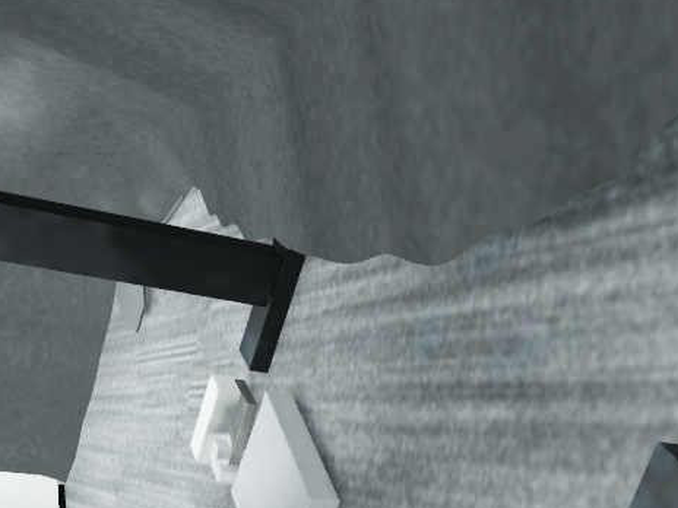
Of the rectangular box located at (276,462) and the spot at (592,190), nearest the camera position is the spot at (592,190).
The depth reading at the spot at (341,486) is 1.44 metres.
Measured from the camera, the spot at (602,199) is 1.04 metres away.
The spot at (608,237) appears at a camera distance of 1.02 metres.
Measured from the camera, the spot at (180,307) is 2.28 metres away.
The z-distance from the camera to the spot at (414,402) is 1.31 metres.
